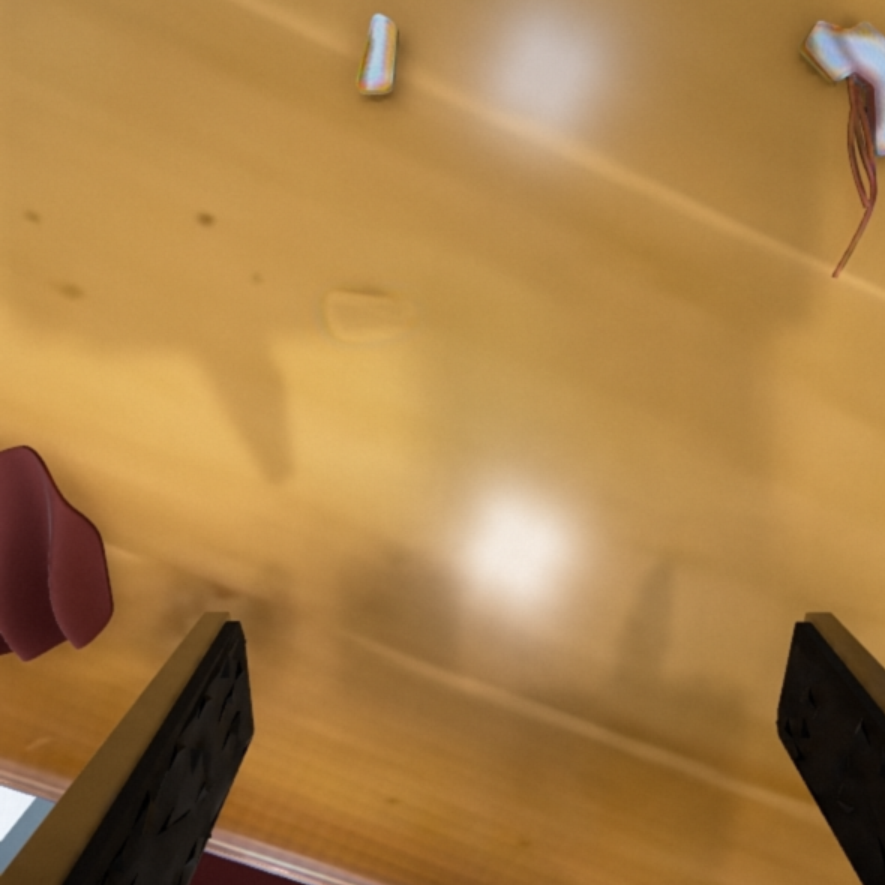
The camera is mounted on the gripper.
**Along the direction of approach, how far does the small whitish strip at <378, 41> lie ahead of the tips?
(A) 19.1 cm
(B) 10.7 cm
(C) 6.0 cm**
C

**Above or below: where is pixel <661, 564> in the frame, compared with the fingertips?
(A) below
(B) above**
B

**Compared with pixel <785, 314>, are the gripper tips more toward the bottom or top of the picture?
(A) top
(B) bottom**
B

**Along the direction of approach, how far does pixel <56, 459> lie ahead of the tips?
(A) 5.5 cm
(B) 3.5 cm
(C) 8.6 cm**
A

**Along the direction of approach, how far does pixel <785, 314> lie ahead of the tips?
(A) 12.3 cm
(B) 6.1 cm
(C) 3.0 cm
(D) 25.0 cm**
B

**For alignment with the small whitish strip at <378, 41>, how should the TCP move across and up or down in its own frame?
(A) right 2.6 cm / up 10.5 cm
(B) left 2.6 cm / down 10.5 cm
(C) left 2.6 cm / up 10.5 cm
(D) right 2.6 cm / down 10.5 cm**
C

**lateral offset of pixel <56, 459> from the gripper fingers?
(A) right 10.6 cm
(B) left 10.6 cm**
B

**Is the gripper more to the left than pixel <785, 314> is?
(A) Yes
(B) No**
A

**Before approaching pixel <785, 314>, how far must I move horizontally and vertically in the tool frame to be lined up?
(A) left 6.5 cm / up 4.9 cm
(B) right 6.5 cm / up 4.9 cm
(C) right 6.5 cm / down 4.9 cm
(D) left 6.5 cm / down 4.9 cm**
B

